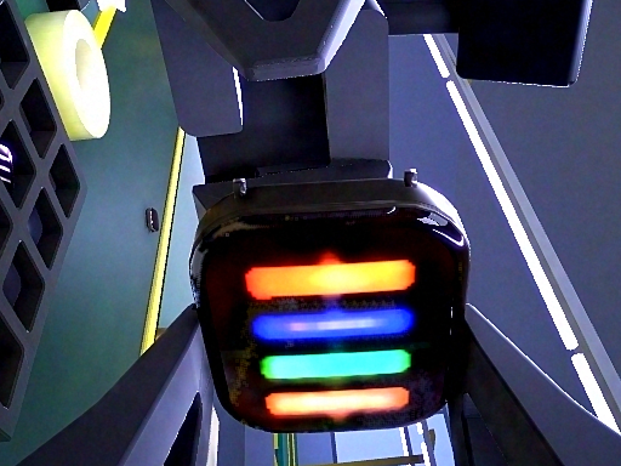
Between pixel (565, 29) and pixel (423, 324), the one that comes first in depth is pixel (423, 324).
Between the black watch located at (362, 308) and pixel (18, 61), the one that comes first in depth is the black watch located at (362, 308).
Between pixel (239, 342) and pixel (101, 415), the one that comes first in depth is pixel (101, 415).
The distance from the camera to pixel (120, 450) is 6.5 cm.
The camera's distance to pixel (334, 221) comes out to 8.5 cm.
The segment joining pixel (334, 221) and pixel (423, 324) has a length of 2.3 cm.
